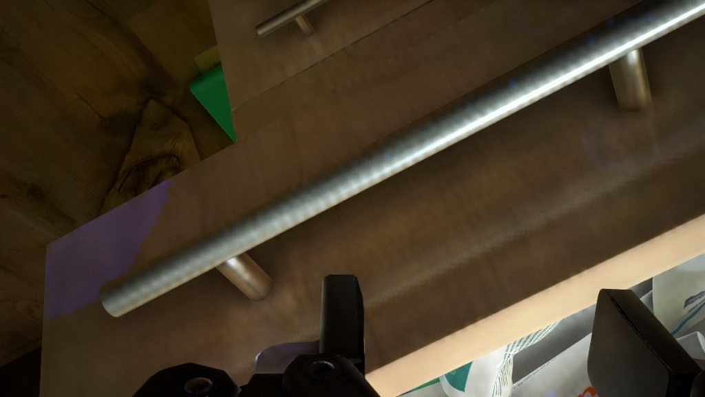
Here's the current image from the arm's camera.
Does the surface at [622, 66] appear on the right-hand side relative to the gripper? True or false?
Answer:
True.
Give the sideways, vertical and forward/back distances from the fingertips to the surface at [637, 219]. I need it in cm.
Answer:
4.9 cm to the right, 1.0 cm up and 3.5 cm forward.
distance camera the surface at [473, 309]
I need it in cm.
Answer:
Approximately 20.7 cm.
